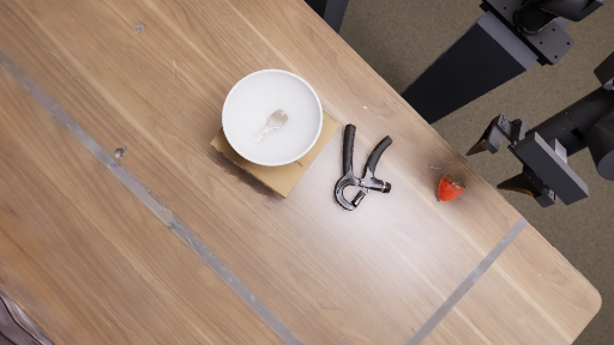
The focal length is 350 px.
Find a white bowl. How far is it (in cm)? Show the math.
Position in the image: (239, 127)
Opposite edges: (222, 117), (322, 117)
Size in the image = 322 - 222 = 100 px
Real size ≈ 14.4 cm
Distance from the camera = focal length · real size / size in the image = 350 · 14.4 / 100 = 50.4 cm
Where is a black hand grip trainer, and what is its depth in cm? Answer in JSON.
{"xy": [348, 152], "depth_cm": 63.6}
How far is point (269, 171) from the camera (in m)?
0.56
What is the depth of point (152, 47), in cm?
65.4
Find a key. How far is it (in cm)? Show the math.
Position in the image: (277, 119)
Opposite edges: (256, 141), (284, 112)
Size in the image = √((284 - 256)² + (141 - 112)²) = 40 px
Real size ≈ 6.5 cm
Distance from the camera = focal length · real size / size in the image = 350 · 6.5 / 40 = 56.9 cm
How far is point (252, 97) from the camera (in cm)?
53.5
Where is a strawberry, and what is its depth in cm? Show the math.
Position in the image: (449, 187)
Opposite edges: (452, 176), (452, 200)
Size in the image = 200 - 176 = 24 px
Real size ≈ 4.3 cm
Distance from the camera = focal length · real size / size in the image = 350 · 4.3 / 24 = 62.7 cm
